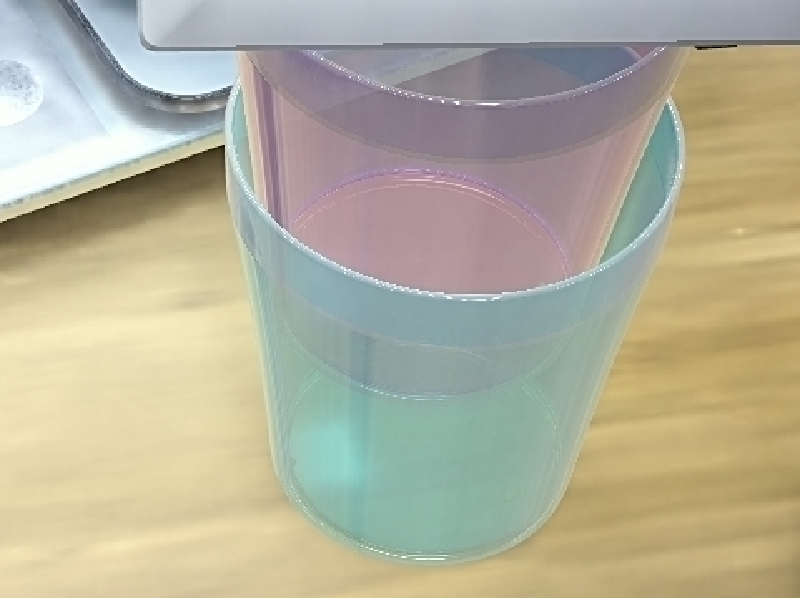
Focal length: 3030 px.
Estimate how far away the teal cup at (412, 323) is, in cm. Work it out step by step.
Actual size ≈ 6.2 cm
Edges: (251, 315), (625, 334)
Size in pixels = √((625 - 251)² + (334 - 315)²) = 374 px
Distance from the camera = focal length × actual size / size in pixels = 3030 × 6.2 / 374 = 50.2 cm
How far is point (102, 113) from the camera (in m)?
0.594
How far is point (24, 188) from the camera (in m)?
0.580
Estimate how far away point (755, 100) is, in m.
0.622
